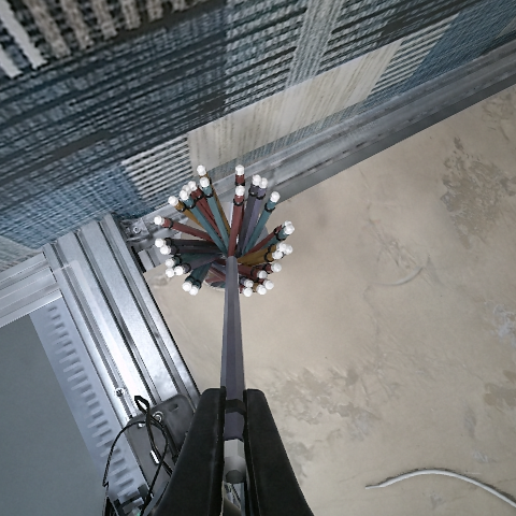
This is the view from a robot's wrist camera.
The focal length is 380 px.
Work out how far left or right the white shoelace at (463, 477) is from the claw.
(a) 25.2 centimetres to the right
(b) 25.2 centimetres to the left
(a) 25.2 centimetres to the right
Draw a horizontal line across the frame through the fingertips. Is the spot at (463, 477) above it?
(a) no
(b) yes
(a) no
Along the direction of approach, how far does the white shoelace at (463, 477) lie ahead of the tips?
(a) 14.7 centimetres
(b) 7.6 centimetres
(a) 14.7 centimetres
